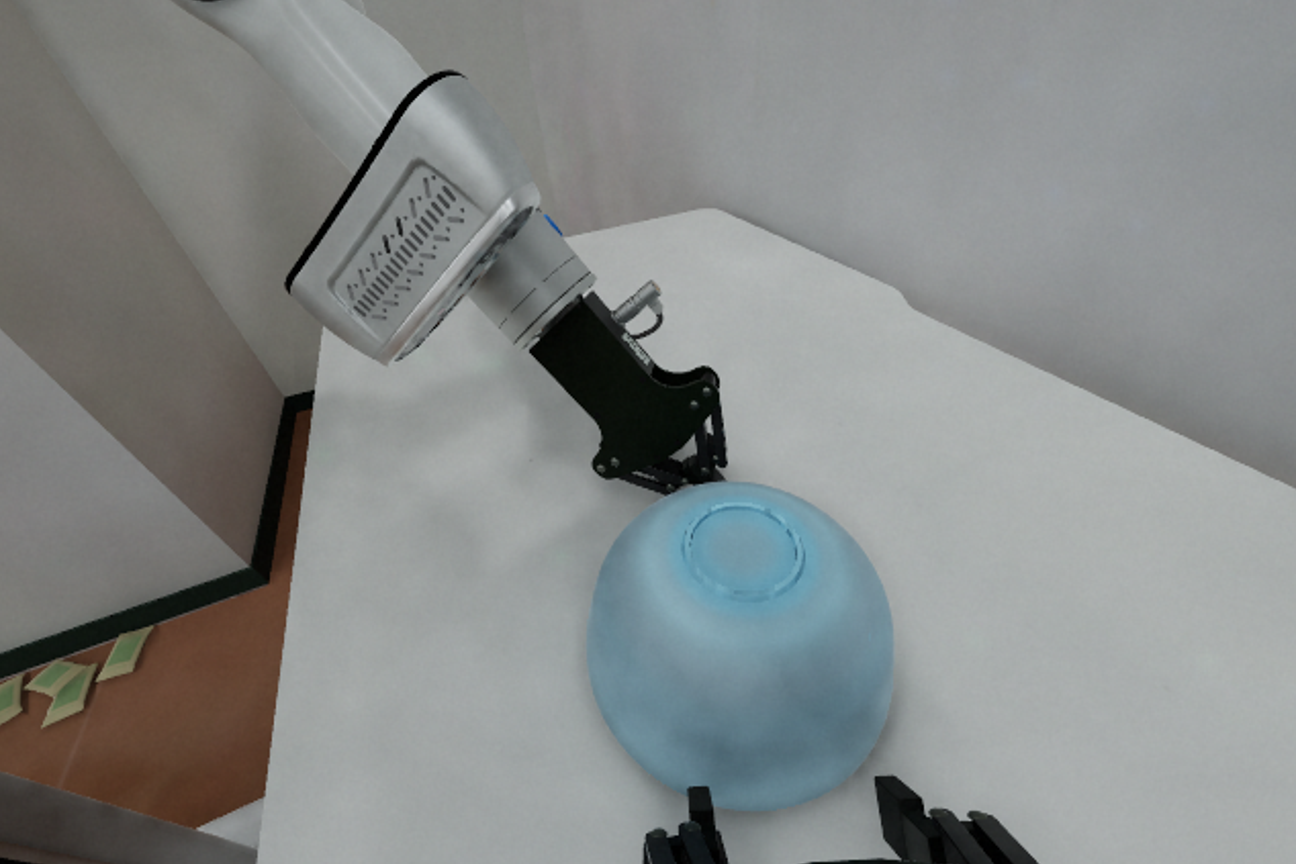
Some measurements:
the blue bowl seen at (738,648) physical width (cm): 12.7
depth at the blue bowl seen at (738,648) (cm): 17.1
